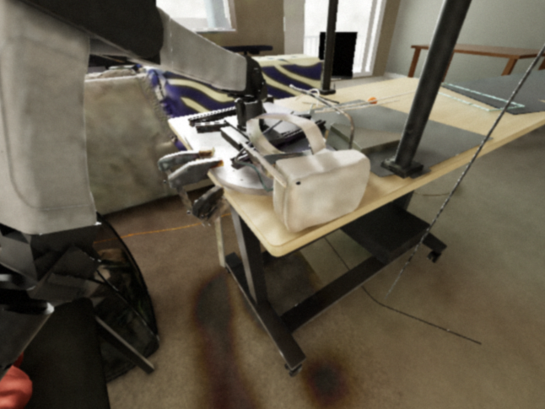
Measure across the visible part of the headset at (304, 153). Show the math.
Physical span ≈ 18.5 cm
Edges: (284, 113), (338, 217)
Span in pixels = √((338 - 284)² + (217 - 113)²) = 117 px
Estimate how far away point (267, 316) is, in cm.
90.5
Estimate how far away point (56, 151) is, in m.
0.21
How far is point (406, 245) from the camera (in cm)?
112.0
